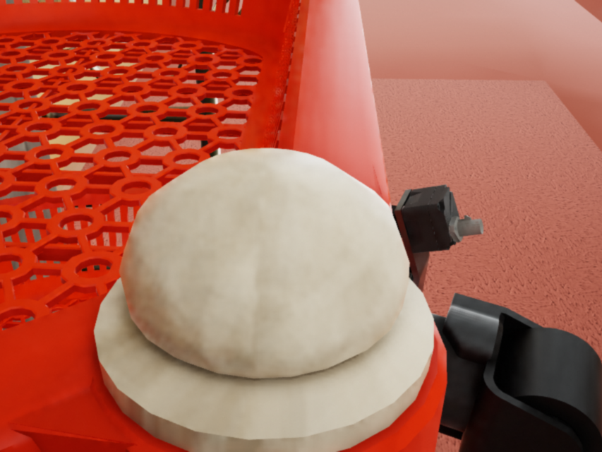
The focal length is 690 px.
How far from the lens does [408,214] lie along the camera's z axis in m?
0.335

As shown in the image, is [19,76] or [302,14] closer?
[302,14]

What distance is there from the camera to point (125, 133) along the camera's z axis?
22.8 cm

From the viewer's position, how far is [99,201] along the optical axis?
1.313 ft

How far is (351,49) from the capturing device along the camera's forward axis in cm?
11.1

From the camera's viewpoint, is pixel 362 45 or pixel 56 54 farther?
pixel 56 54

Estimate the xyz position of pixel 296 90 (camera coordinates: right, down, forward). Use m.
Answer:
(-0.001, -0.019, 0.095)

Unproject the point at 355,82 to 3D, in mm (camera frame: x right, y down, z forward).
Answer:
(8, -20, 97)

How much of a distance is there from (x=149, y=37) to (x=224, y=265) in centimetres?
31.5

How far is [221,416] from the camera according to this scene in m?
0.039

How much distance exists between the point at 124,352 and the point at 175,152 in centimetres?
17.6

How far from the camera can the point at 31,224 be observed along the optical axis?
0.577 feet

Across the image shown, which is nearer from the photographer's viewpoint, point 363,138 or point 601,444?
point 363,138

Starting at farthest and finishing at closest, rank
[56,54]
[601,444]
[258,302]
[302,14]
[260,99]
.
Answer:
[601,444]
[56,54]
[260,99]
[302,14]
[258,302]

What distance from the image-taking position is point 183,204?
0.134 feet

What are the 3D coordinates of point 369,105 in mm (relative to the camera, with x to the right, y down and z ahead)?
(9, -16, 91)

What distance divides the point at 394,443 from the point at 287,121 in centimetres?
5.3

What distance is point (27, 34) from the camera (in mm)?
327

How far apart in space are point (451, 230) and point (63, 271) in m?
0.216

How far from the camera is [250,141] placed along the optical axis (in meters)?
0.220

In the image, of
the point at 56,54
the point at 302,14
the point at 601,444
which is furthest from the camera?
the point at 601,444

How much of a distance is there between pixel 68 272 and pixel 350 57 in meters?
0.086
